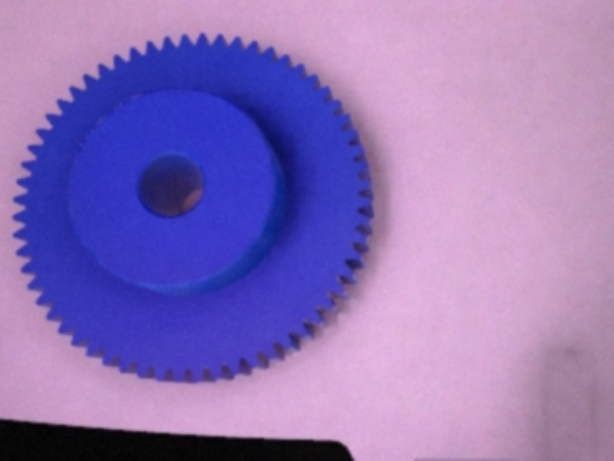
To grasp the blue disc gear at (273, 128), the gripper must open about 6.1 centimeters.
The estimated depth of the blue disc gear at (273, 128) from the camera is 13.2 centimeters.
